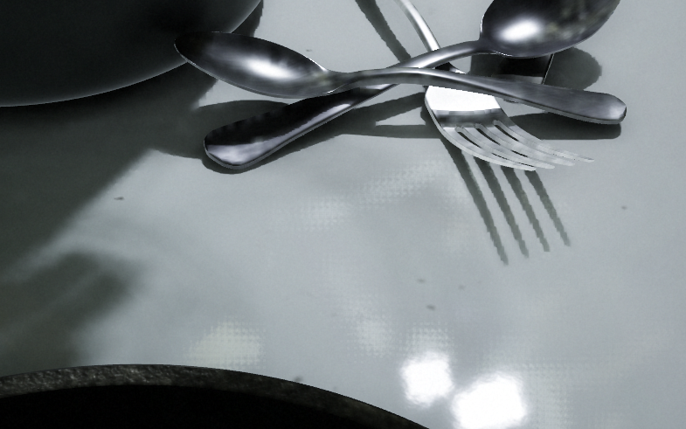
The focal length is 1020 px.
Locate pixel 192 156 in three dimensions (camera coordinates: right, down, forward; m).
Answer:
(-0.043, -0.016, 0.291)

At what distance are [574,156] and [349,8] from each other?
4.48 inches

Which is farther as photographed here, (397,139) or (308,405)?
(397,139)

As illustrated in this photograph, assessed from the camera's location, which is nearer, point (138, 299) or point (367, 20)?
point (138, 299)

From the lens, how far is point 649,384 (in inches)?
9.59

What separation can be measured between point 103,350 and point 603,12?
19.7 centimetres

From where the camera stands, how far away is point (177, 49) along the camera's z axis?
291 mm

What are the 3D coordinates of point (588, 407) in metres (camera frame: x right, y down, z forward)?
(0.057, 0.045, 0.237)

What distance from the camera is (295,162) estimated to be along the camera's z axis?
0.293 metres

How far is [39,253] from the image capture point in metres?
0.258

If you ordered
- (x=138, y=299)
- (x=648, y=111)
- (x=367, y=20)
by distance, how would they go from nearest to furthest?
(x=138, y=299) < (x=648, y=111) < (x=367, y=20)

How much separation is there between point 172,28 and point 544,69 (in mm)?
121

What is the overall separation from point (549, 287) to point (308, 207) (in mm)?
68

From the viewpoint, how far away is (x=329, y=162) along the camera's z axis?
11.59 inches

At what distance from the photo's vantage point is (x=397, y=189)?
0.288 m

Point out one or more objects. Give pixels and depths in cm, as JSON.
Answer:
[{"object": "large spoon", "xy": [576, 10], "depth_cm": 34.3}, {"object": "small silver spoon", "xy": [261, 74], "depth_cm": 30.5}, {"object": "silver fork", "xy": [442, 102], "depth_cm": 31.4}]

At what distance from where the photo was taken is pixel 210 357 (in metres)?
0.238

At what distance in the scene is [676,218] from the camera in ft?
0.948
